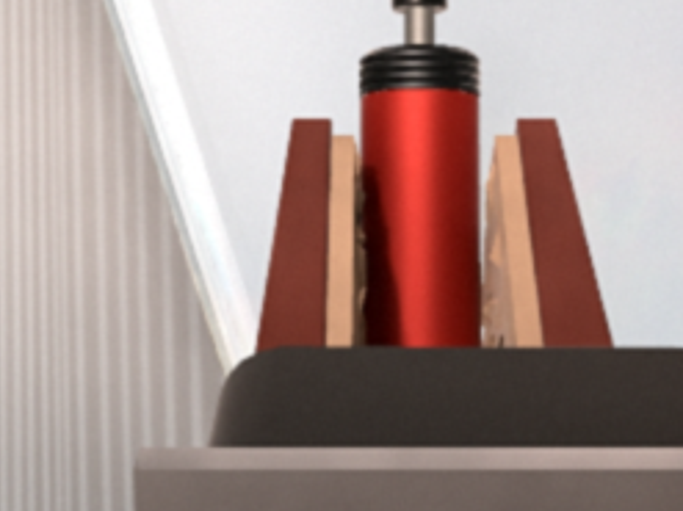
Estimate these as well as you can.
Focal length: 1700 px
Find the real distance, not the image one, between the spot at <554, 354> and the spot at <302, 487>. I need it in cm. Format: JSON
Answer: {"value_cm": 1.9}
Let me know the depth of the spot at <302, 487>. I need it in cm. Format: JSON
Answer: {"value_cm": 6.1}
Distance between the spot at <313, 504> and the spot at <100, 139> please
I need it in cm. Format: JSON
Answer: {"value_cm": 17.3}
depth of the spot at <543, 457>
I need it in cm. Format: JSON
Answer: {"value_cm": 6.2}
